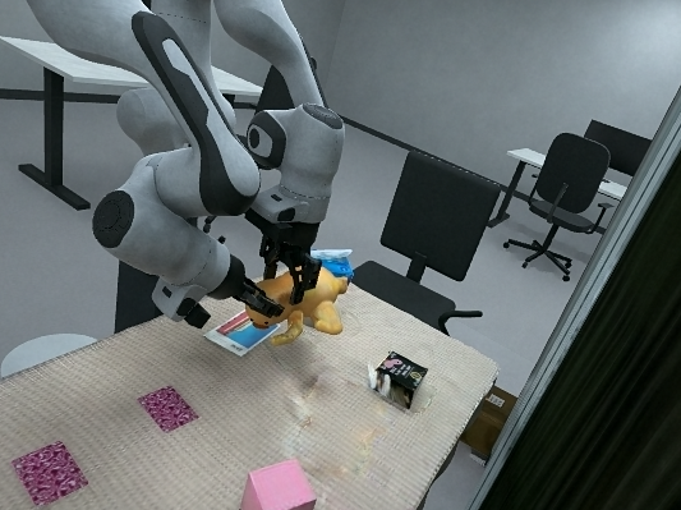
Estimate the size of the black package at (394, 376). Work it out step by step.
Actual size ≈ 11.1 cm
Opposite edges: (369, 363), (418, 389)
Size in the image = √((418 − 369)² + (389 − 363)²) = 55 px
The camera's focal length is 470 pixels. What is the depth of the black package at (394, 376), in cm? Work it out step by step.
Depth = focal length × actual size ÷ size in the image = 470 × 11.1 ÷ 55 = 94.9 cm
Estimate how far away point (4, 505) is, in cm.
57.3
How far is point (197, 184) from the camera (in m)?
0.605
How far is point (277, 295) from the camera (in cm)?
84.1
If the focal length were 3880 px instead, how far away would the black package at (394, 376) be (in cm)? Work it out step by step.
Depth = focal length × actual size ÷ size in the image = 3880 × 11.1 ÷ 55 = 783.1 cm
